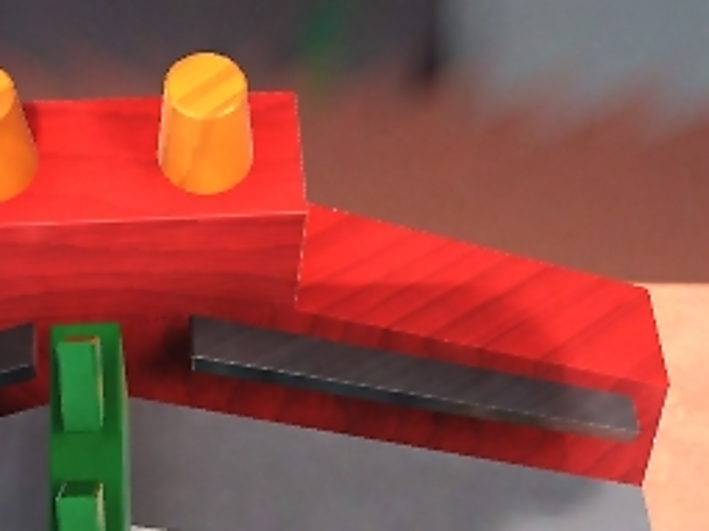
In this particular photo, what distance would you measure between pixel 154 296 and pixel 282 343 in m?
0.016

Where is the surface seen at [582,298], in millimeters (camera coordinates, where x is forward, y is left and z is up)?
(167, -27, -4)

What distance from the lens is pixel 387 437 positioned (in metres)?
0.174

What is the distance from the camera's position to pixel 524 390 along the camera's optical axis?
0.160 metres

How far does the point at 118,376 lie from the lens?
11.3cm

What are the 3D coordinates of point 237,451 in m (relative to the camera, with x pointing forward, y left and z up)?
(0.132, 0.011, -0.018)

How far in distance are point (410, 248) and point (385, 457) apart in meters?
0.026

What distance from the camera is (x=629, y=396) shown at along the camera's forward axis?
169mm

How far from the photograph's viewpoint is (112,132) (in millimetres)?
128

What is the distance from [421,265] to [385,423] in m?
0.025

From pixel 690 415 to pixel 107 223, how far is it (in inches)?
10.39

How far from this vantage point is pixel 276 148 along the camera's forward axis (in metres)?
0.128

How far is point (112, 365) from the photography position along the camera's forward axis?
4.48 inches

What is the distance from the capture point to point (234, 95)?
118 millimetres

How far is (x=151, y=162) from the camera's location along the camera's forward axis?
12.6 centimetres

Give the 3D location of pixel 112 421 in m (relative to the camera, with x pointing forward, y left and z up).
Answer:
(0.111, 0.020, -0.013)
